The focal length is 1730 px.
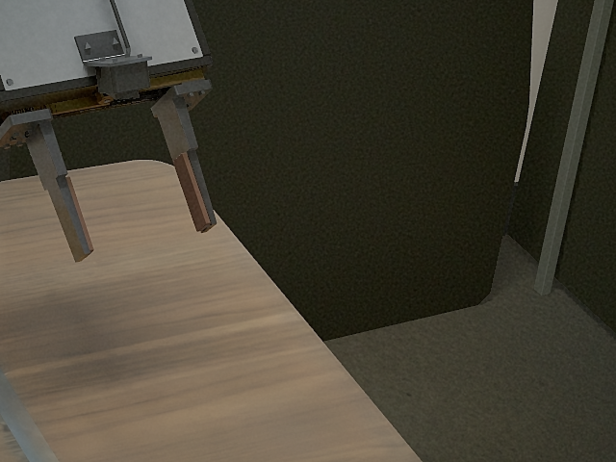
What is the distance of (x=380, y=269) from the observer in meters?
2.61

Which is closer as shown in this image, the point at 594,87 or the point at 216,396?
the point at 216,396

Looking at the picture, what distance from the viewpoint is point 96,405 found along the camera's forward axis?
3.486 ft

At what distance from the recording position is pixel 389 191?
8.313ft

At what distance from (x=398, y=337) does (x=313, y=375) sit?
1562mm

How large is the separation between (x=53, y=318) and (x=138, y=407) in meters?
0.10

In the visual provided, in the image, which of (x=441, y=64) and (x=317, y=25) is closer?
(x=317, y=25)

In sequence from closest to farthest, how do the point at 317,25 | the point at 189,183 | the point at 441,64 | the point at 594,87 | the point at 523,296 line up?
the point at 189,183 < the point at 317,25 < the point at 441,64 < the point at 594,87 < the point at 523,296

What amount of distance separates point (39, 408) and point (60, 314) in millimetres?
100

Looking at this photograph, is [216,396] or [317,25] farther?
[317,25]

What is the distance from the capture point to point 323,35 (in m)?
2.32

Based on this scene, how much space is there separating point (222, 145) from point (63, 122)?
0.25 meters

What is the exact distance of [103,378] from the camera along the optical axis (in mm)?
1086

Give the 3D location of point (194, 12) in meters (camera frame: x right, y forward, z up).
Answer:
(-0.069, 1.055, 0.133)

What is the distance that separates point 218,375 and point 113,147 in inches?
46.16

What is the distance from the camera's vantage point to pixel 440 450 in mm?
2449

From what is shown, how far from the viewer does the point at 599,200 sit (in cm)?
269.4

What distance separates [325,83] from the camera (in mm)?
2363

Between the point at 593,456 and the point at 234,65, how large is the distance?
77.0 centimetres

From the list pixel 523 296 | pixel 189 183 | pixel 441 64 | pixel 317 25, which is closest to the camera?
pixel 189 183

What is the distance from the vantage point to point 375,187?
251.6 centimetres

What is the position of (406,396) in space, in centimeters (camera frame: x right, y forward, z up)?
(14.5, 254.7, -24.3)

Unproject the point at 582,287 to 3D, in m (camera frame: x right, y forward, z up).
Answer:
(0.440, 2.770, -0.090)
